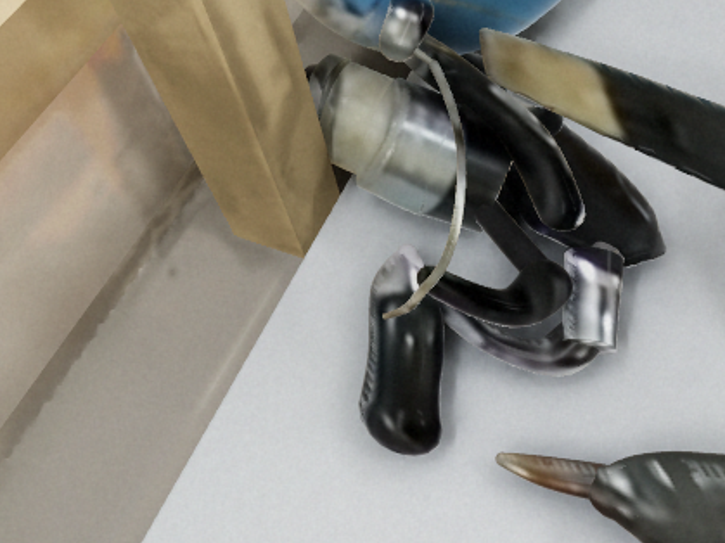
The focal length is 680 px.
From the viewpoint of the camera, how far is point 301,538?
183 mm

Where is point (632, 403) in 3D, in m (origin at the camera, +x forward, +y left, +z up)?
(0.190, -0.073, -0.036)

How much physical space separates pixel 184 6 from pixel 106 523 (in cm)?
14.5

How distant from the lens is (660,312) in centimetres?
20.3

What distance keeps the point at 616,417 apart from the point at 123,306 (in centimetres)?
16.3

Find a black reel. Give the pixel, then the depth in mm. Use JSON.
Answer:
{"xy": [516, 142], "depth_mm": 193}

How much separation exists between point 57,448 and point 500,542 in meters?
0.137

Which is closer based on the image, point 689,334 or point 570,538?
point 570,538

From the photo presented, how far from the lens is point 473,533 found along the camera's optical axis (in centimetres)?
17.8

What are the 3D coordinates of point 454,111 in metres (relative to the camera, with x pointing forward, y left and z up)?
(0.175, -0.023, 0.041)

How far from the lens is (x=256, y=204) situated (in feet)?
0.718

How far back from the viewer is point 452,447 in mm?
191

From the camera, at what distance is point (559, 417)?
19.1 cm

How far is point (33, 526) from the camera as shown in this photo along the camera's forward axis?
0.200 metres

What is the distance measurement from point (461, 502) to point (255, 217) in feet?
0.360

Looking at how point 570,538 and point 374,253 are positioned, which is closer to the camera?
point 570,538

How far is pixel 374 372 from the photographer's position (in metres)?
0.188

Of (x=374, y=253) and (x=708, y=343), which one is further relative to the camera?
(x=374, y=253)
